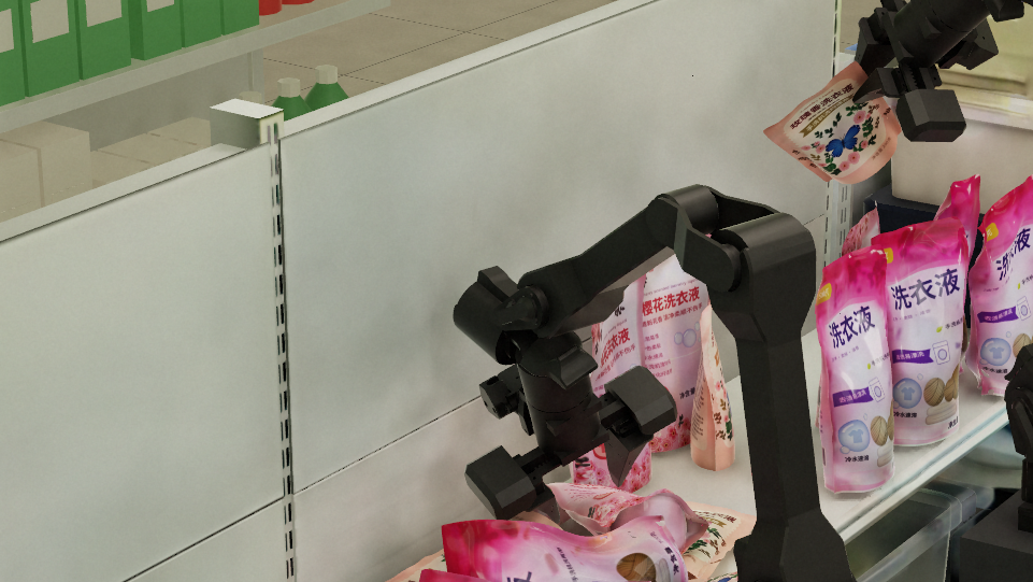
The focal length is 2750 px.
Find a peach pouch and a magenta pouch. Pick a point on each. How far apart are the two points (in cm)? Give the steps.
Peach pouch: at (830, 145), depth ≈ 260.9 cm
Magenta pouch: at (547, 553), depth ≈ 228.4 cm
Gap across the image ≈ 45.0 cm
Depth gap = 260.9 - 228.4 = 32.5 cm
Straight-line distance = sqrt(gap across the image^2 + depth gap^2) = sqrt(45.0^2 + 32.5^2) = 55.5 cm
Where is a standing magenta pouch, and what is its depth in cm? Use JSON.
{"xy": [1017, 265], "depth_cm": 278.1}
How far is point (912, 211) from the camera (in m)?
2.965
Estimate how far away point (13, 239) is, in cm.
192.0
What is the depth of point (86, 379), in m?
2.018
